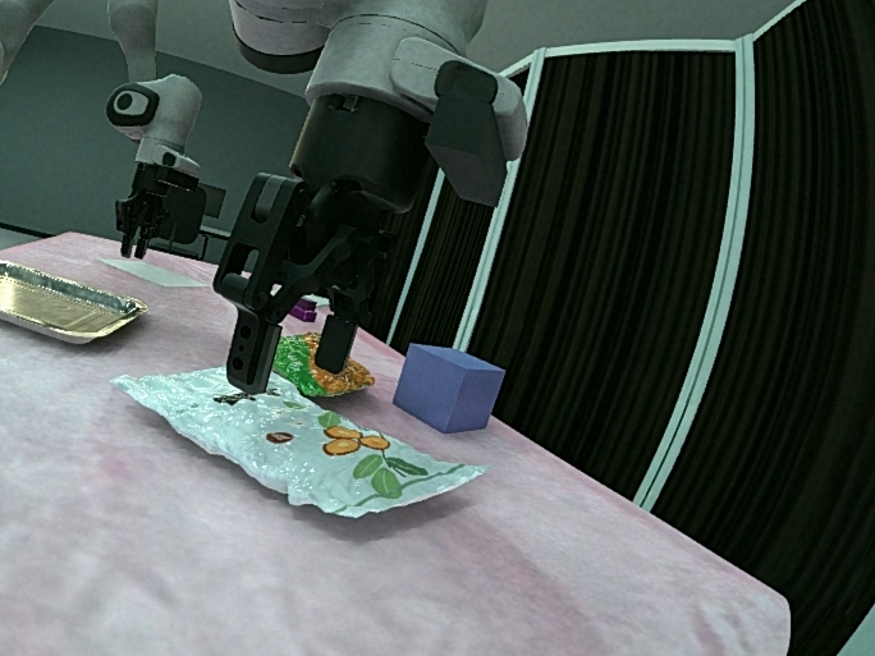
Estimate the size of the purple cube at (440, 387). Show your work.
Actual span: about 10.7 cm
Edge pixels: (400, 374), (493, 405)
Span in pixels = sqrt((493 - 400)^2 + (405 - 374)^2) = 98 px
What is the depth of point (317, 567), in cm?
16.8
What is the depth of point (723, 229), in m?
0.587
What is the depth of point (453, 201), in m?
1.285
